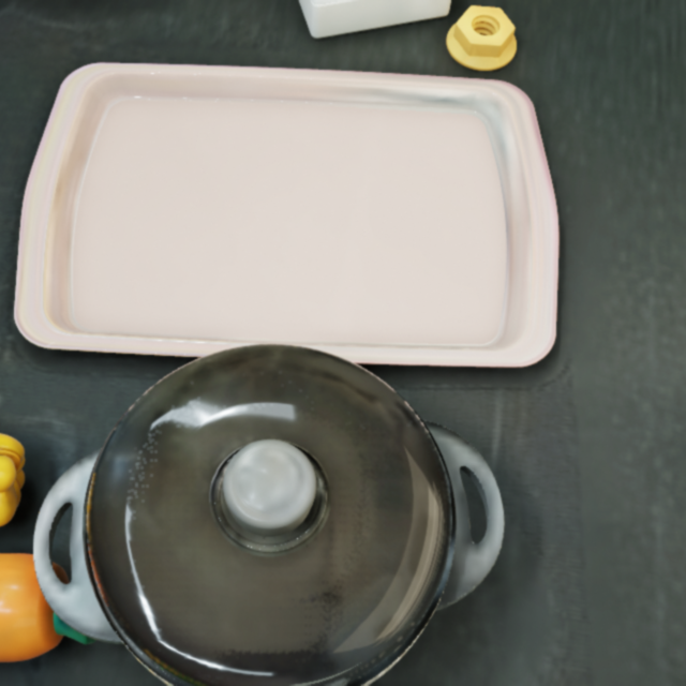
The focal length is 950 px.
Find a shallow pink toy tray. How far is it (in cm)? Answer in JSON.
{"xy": [217, 222], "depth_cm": 41.1}
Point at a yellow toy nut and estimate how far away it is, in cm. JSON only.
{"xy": [465, 44], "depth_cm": 45.4}
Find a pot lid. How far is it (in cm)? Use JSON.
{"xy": [214, 572], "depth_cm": 27.4}
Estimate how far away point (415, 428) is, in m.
0.300
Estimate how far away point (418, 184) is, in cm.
42.4
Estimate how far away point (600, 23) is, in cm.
47.7
